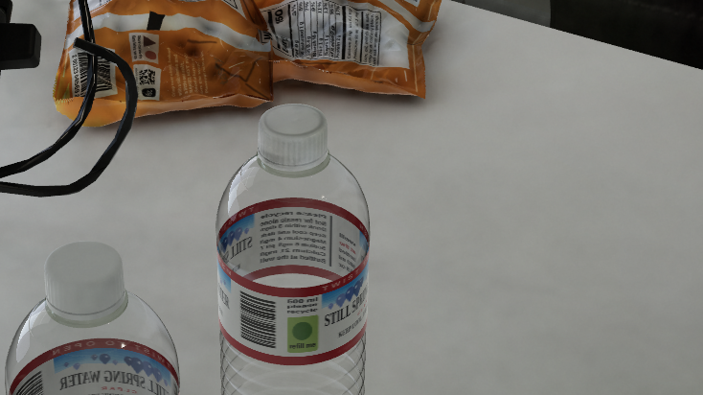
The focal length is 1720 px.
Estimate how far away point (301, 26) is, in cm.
111.1
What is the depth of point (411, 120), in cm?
105.6
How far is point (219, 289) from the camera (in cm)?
71.5
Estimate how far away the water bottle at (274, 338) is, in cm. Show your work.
Physical size ≈ 6.2 cm
Edges: (219, 338), (365, 338)
Size in pixels = 365 − 219 = 146 px
Depth = focal length × physical size / size in pixels = 1720 × 6.2 / 146 = 73.0 cm
